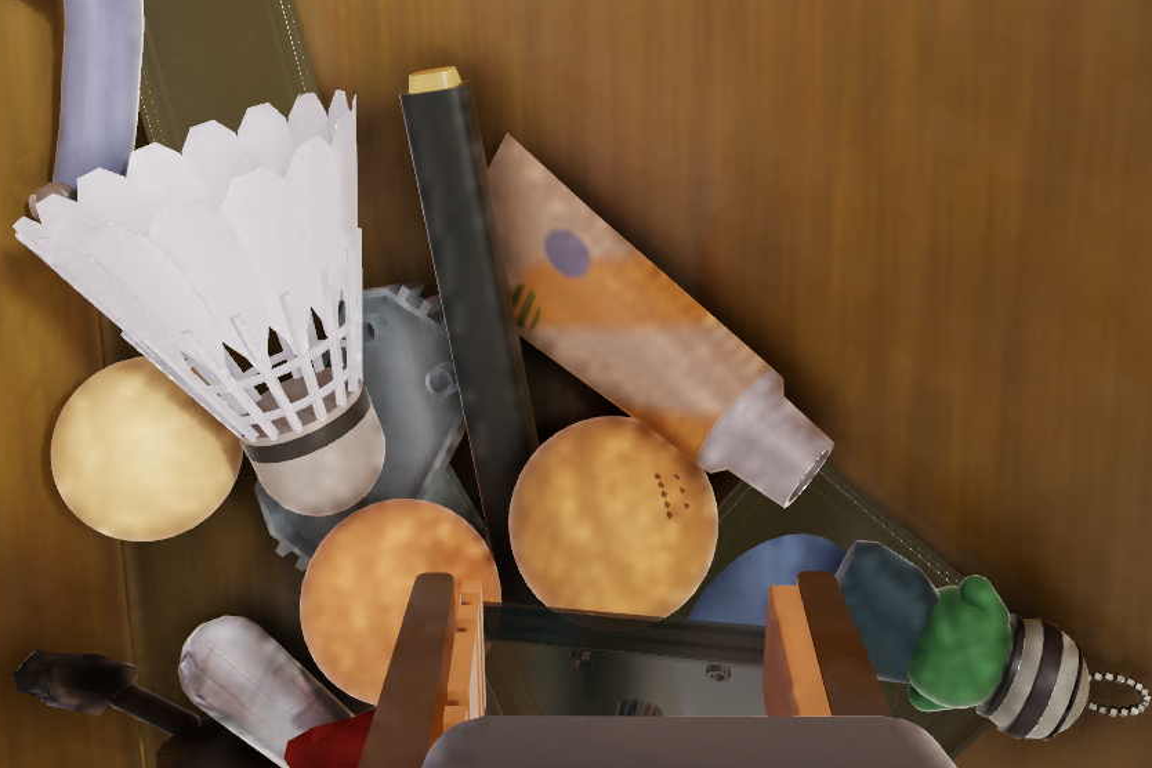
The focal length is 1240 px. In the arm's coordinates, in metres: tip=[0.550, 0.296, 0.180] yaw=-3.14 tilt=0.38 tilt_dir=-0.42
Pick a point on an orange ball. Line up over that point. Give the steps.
Orange ball: pixel (625, 485)
Going straight down, the gripper lands at: (800, 345)
Gap right in the image ≈ -0.024 m
Gap up in the image ≈ -0.018 m
Image right, in the arm's axes = (cos(yaw), sin(yaw)) = (cos(-3.14), sin(-3.14)) = (-1.000, -0.002)
Image up, in the arm's axes = (-sin(yaw), cos(yaw)) = (0.002, -1.000)
Move = gap right × image right + gap up × image up = -0.024 × (-1.000, -0.002) + (-0.018) × (0.002, -1.000) = (0.024, 0.018) m
New position = tip + move = (0.550, 0.296) + (0.024, 0.018) = (0.574, 0.314) m
Distance to move = √(0.024² + 0.018²) = 0.030 m
Lined up before the move (within 0.02 m)? 0.030 ≥ 0.02, so no
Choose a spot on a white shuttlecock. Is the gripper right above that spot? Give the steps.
White shuttlecock: pixel (229, 254)
Going straight down, the gripper lands at: (800, 345)
Gap right in the image ≈ -0.086 m
Gap up in the image ≈ 0.022 m
Image right, in the arm's axes = (cos(yaw), sin(yaw)) = (cos(-3.14), sin(-3.14)) = (-1.000, -0.002)
Image up, in the arm's axes = (-sin(yaw), cos(yaw)) = (0.002, -1.000)
Move = gap right × image right + gap up × image up = -0.086 × (-1.000, -0.002) + 0.022 × (0.002, -1.000) = (0.086, -0.022) m
New position = tip + move = (0.550, 0.296) + (0.086, -0.022) = (0.636, 0.274) m
Distance to move = √(0.086² + (-0.022)²) = 0.089 m
Lined up (within 0.02 m)? 0.089 ≥ 0.02, so no
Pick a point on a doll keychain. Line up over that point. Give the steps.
Doll keychain: pixel (928, 629)
Going straight down, the gripper lands at: (800, 345)
Gap right in the image ≈ 0.027 m
Gap up in the image ≈ -0.040 m
Image right, in the arm's axes = (cos(yaw), sin(yaw)) = (cos(-3.14), sin(-3.14)) = (-1.000, -0.002)
Image up, in the arm's axes = (-sin(yaw), cos(yaw)) = (0.002, -1.000)
Move = gap right × image right + gap up × image up = 0.027 × (-1.000, -0.002) + (-0.040) × (0.002, -1.000) = (-0.027, 0.040) m
New position = tip + move = (0.550, 0.296) + (-0.027, 0.040) = (0.523, 0.336) m
Distance to move = √((-0.027)² + 0.040²) = 0.048 m
Lined up before the move (within 0.02 m)? 0.048 ≥ 0.02, so no
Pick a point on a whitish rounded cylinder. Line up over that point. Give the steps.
Whitish rounded cylinder: pixel (249, 666)
Going straight down, the gripper lands at: (800, 345)
Gap right in the image ≈ -0.115 m
Gap up in the image ≈ -0.082 m
Image right, in the arm's axes = (cos(yaw), sin(yaw)) = (cos(-3.14), sin(-3.14)) = (-1.000, -0.002)
Image up, in the arm's axes = (-sin(yaw), cos(yaw)) = (0.002, -1.000)
Move = gap right × image right + gap up × image up = -0.115 × (-1.000, -0.002) + (-0.082) × (0.002, -1.000) = (0.115, 0.082) m
New position = tip + move = (0.550, 0.296) + (0.115, 0.082) = (0.665, 0.378) m
Distance to move = √(0.115² + 0.082²) = 0.141 m
Lined up before the move (within 0.02 m)? 0.141 ≥ 0.02, so no
